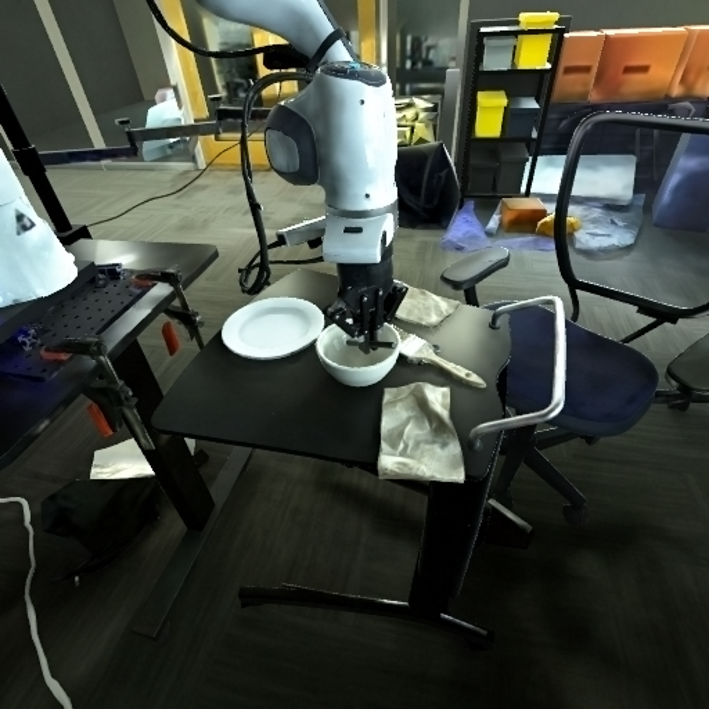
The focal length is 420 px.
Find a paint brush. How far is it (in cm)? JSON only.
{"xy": [418, 353], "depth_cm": 70.8}
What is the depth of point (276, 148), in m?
0.49
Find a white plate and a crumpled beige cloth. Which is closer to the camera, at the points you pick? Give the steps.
White plate: at (265, 320), depth: about 82.5 cm
Crumpled beige cloth: at (421, 445), depth: about 56.6 cm
Comparison: 56.6 < 82.5
Closer: crumpled beige cloth
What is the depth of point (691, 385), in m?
0.75
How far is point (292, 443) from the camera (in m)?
0.59
